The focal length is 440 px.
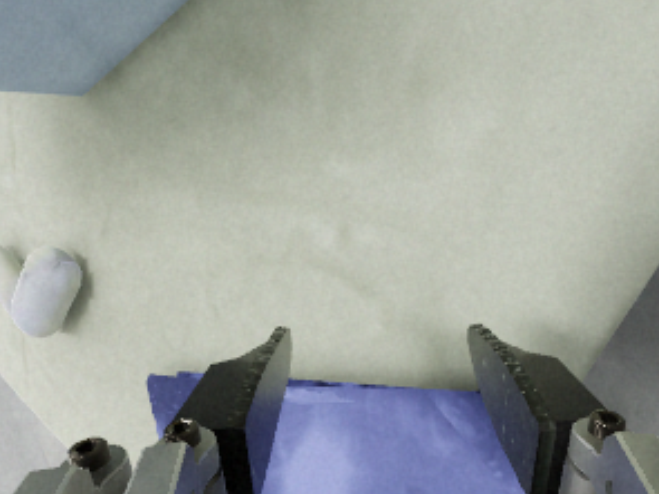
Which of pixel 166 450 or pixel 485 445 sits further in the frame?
pixel 485 445

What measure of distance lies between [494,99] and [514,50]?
0.053 feet

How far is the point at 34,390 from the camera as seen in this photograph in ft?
1.75

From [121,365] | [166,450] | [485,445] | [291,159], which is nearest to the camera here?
[166,450]

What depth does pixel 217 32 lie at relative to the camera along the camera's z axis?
0.855 ft

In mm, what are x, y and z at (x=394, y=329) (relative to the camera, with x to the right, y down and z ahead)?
(33, 42, 205)

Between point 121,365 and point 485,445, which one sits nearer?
point 485,445

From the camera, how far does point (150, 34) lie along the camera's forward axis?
297 mm

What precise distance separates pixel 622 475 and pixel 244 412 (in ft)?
0.20

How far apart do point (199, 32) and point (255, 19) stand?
4.3 cm

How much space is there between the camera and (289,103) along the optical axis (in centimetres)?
23.4

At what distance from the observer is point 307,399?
219 mm

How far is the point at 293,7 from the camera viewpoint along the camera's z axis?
22.6 centimetres

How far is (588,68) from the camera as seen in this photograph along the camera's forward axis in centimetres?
14.9

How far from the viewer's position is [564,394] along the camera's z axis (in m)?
0.08

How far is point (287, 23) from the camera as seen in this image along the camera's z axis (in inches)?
9.05

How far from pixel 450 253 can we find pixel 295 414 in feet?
0.38

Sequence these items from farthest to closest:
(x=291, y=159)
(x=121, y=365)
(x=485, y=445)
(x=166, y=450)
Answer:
(x=121, y=365) > (x=291, y=159) > (x=485, y=445) > (x=166, y=450)

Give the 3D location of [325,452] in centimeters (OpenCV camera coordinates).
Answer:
(-0.1, 10.8, 21.1)

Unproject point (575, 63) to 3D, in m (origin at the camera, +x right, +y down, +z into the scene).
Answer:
(0.083, -0.058, 0.152)

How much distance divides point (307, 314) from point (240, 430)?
0.546 ft

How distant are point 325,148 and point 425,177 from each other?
0.183ft

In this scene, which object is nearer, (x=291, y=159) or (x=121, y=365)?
(x=291, y=159)
